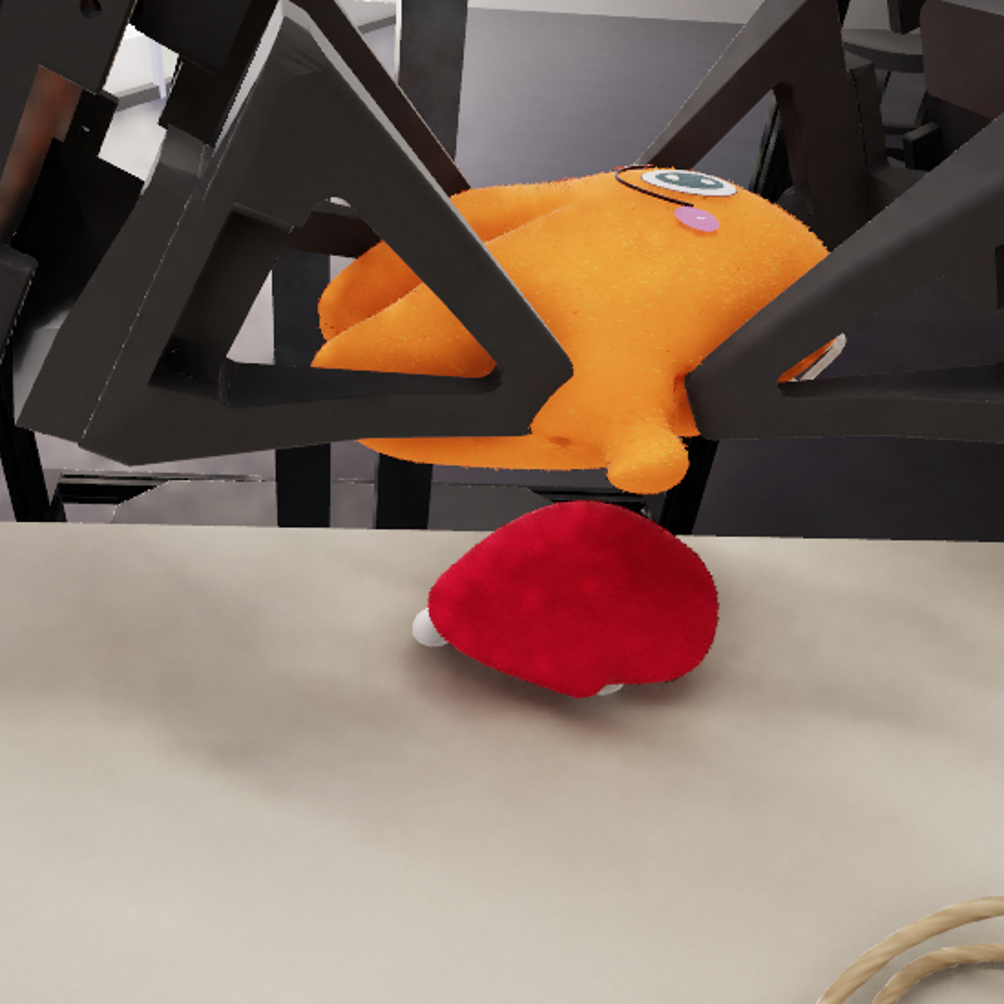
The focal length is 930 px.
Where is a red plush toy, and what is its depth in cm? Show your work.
Position in the image: (586, 617)
Edges: (465, 554), (711, 644)
Size in the image = √((711 − 465)² + (644 − 554)²) = 262 px
Actual size ≈ 6.9 cm
Distance from the camera = focal length × actual size ÷ size in the image = 930 × 6.9 ÷ 262 = 24.5 cm
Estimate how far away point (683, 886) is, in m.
0.207
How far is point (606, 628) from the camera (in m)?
0.232
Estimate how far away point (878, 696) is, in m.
0.258
